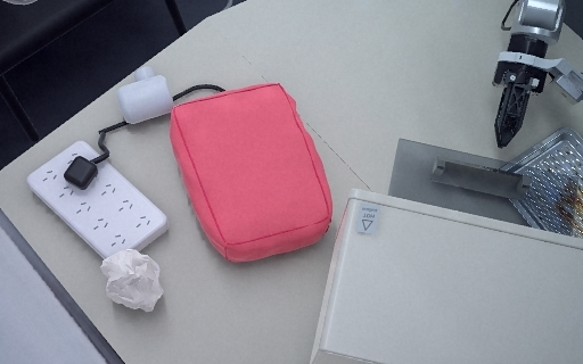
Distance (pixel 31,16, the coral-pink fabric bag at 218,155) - 79.5 centimeters.
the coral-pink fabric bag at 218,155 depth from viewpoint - 98.3 centimeters.
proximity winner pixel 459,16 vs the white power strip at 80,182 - The white power strip at 80,182.
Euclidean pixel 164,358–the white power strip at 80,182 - 23.8 centimeters.
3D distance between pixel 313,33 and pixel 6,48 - 72.0 centimeters.
